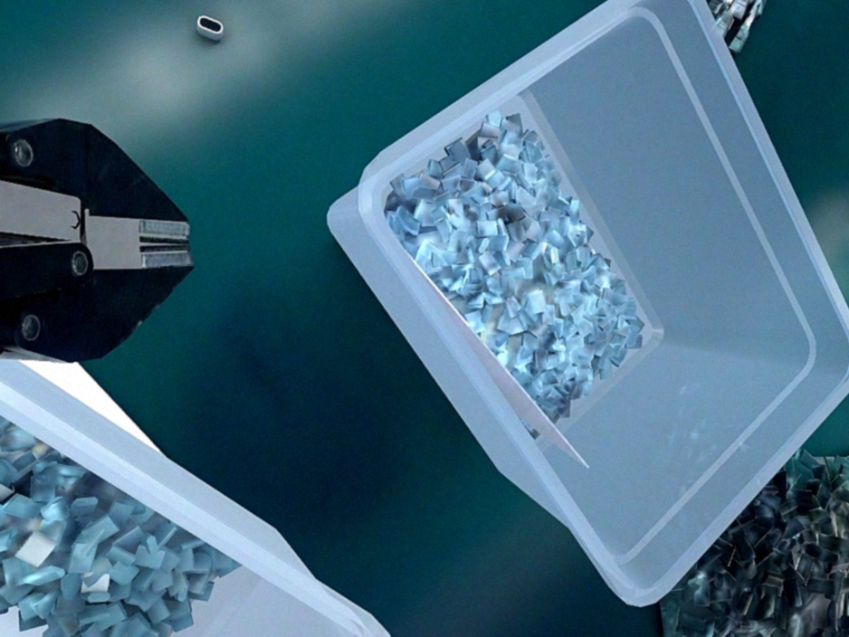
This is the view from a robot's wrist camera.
**State whether point (767, 45) appears left or right of the gripper. Answer in a sentence.**
For alignment with point (767, 45), the direction of travel is right.

**What's the hand-relative offset to point (490, 181)? Answer in a sentence.**
My fingers reach point (490, 181) once I move 7.7 cm right, 3.4 cm up and 18.8 cm forward.

**The gripper should point straight at point (42, 566). How far must it move in each in-plane direction? Answer in a sentence.**
Aiming the tool tip at point (42, 566) without moving forward requires 9.1 cm left and 12.5 cm down.

**Compute the distance along the gripper's forward axis from the finger tips to point (767, 45). Answer in a sentence.**
Point (767, 45) lies ahead of the gripper tips, along the gripper axis, by 30.6 cm.

**fingertips to point (42, 566), forward component along the tool axis only? Answer in a sentence.**
The fingertips would draw even with point (42, 566) after a forward move of 7.8 cm.

**In the gripper's camera frame: up or down to point at point (767, 45)? Answer in a sentence.**
For pointing at point (767, 45), the required shift in the wrist image is up.

